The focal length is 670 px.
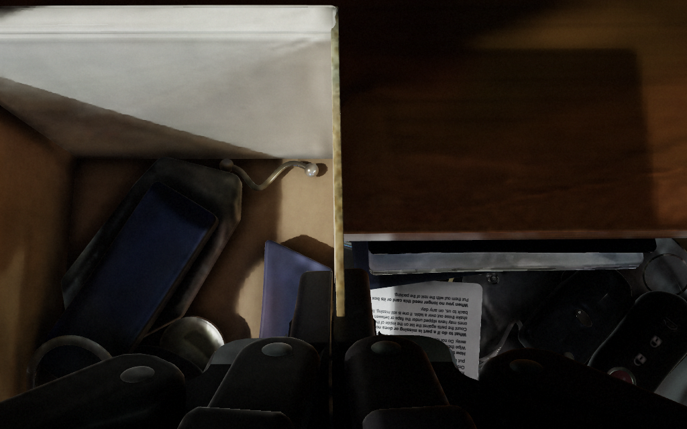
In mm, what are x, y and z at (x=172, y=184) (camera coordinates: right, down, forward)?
(-49, -9, 194)

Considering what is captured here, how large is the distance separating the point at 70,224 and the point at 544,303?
22.0cm

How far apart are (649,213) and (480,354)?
0.13m

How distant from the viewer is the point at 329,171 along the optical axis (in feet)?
0.66

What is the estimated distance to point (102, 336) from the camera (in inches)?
6.98

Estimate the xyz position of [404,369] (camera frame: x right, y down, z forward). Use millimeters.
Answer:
(8, 20, 89)

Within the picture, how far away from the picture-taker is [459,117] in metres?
0.23

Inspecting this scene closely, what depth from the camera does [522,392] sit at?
0.08 m

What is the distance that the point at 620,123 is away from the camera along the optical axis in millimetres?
234

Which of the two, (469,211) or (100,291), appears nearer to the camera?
(100,291)

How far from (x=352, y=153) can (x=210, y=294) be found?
2.80 inches

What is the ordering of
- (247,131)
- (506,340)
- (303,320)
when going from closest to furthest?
(303,320) → (247,131) → (506,340)

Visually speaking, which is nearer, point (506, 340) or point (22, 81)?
point (22, 81)

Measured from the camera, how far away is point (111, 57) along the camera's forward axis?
0.13 meters

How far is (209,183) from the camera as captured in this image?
19.4cm

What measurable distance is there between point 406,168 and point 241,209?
0.06 meters

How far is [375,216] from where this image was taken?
0.23 meters
